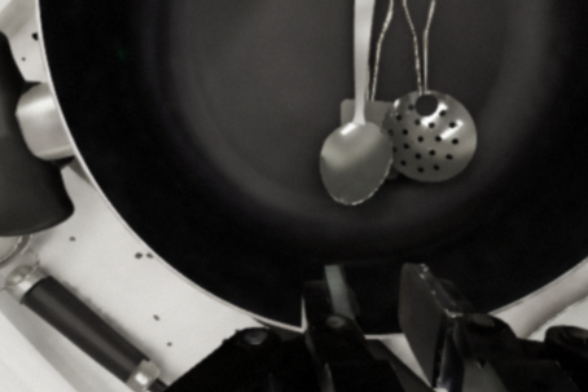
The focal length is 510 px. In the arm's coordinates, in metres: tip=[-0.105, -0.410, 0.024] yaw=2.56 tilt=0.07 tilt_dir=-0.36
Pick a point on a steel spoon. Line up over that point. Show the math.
Steel spoon: pixel (352, 167)
Going straight down, the gripper lands at: (345, 203)
Offset right in the picture ≈ 0.004 m
Offset up in the picture ≈ 0.016 m
Picture right, in the arm's axes = (cos(yaw), sin(yaw)) = (cos(2.56), sin(2.56)) = (-0.836, 0.549)
Picture up, in the arm's axes = (-sin(yaw), cos(yaw)) = (-0.549, -0.836)
Move = offset right × picture right + offset up × picture up = 0.004 × (-0.836, 0.549) + 0.016 × (-0.549, -0.836) = (-0.012, -0.011) m
Goal = tip + move = (-0.105, -0.410) + (-0.012, -0.011) = (-0.117, -0.421) m
Distance to move = √((-0.012)² + (-0.011)²) = 0.016 m
Lined up before the move (within 0.02 m)? 0.016 < 0.02, so yes
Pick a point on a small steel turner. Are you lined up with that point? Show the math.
Small steel turner: pixel (376, 114)
Going straight down, the gripper lands at: (345, 203)
Offset right in the picture ≈ 0.017 m
Offset up in the picture ≈ 0.043 m
Picture right, in the arm's axes = (cos(yaw), sin(yaw)) = (cos(2.56), sin(2.56)) = (-0.836, 0.549)
Picture up, in the arm's axes = (-sin(yaw), cos(yaw)) = (-0.549, -0.836)
Move = offset right × picture right + offset up × picture up = 0.017 × (-0.836, 0.549) + 0.043 × (-0.549, -0.836) = (-0.038, -0.027) m
Goal = tip + move = (-0.105, -0.410) + (-0.038, -0.027) = (-0.143, -0.437) m
Distance to move = √((-0.038)² + (-0.027)²) = 0.047 m
Lined up (within 0.02 m)? 0.047 ≥ 0.02, so no
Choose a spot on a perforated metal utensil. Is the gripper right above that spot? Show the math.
Perforated metal utensil: pixel (460, 115)
Going straight down, the gripper lands at: (345, 203)
Offset right in the picture ≈ 0.063 m
Offset up in the picture ≈ 0.043 m
Picture right, in the arm's axes = (cos(yaw), sin(yaw)) = (cos(2.56), sin(2.56)) = (-0.836, 0.549)
Picture up, in the arm's axes = (-sin(yaw), cos(yaw)) = (-0.549, -0.836)
Move = offset right × picture right + offset up × picture up = 0.063 × (-0.836, 0.549) + 0.043 × (-0.549, -0.836) = (-0.076, -0.001) m
Goal = tip + move = (-0.105, -0.410) + (-0.076, -0.001) = (-0.181, -0.411) m
Distance to move = √((-0.076)² + (-0.001)²) = 0.076 m
Lined up (within 0.02 m)? 0.076 ≥ 0.02, so no
